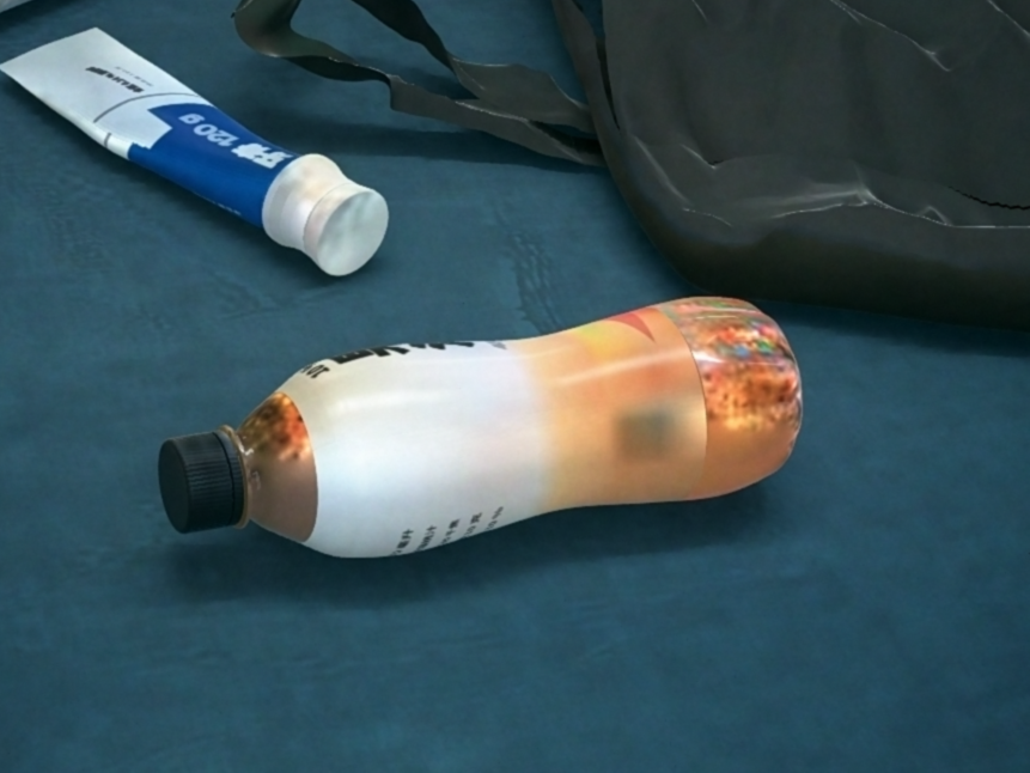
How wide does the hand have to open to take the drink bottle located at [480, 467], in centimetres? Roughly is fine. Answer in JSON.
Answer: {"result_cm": 6}
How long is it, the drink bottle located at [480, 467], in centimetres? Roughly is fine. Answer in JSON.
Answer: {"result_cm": 19}
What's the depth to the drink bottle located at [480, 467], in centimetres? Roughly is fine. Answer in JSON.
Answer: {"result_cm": 97}
